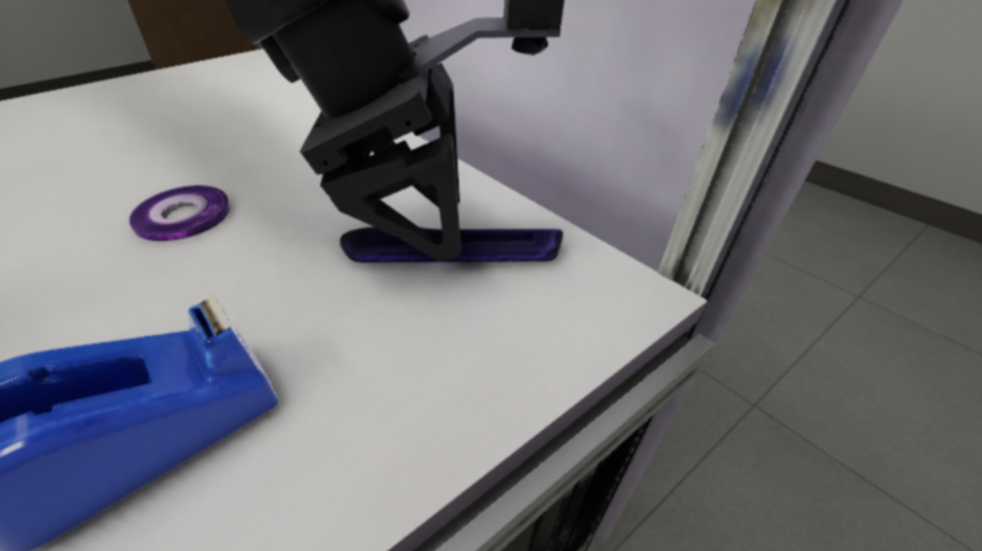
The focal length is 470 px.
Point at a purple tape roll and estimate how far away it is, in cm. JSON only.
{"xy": [145, 214], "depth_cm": 35.0}
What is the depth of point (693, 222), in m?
0.263
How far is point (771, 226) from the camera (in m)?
0.265
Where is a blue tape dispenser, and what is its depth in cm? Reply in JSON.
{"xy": [71, 433], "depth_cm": 16.8}
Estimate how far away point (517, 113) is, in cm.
38.5
